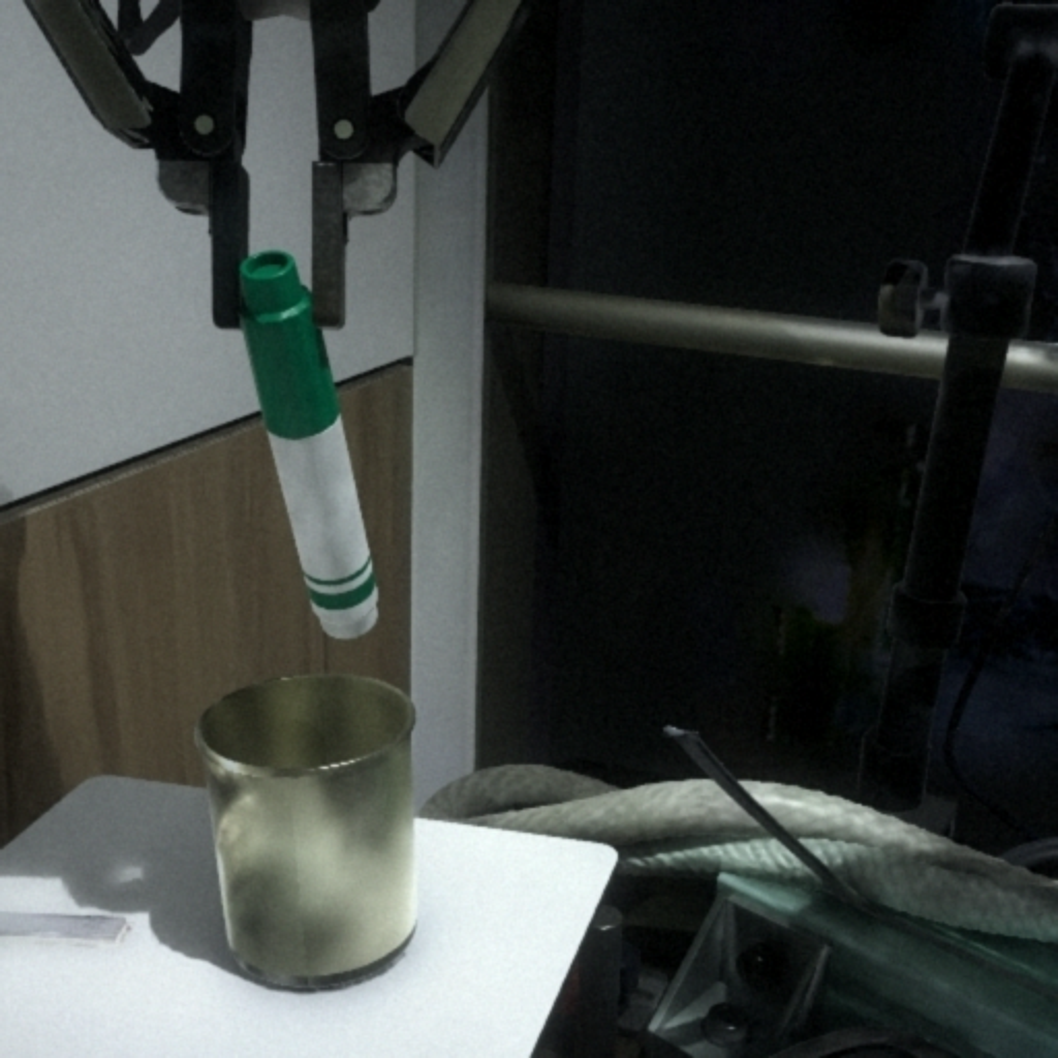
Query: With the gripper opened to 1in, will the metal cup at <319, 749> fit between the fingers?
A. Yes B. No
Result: B.
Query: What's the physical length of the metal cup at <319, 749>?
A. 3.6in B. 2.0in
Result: A.
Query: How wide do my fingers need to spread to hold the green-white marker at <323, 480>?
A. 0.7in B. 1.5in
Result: A.
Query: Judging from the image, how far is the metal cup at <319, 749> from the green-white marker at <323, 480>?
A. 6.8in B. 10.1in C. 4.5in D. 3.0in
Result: C.
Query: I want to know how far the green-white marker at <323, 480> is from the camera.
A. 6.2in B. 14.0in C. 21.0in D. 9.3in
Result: B.
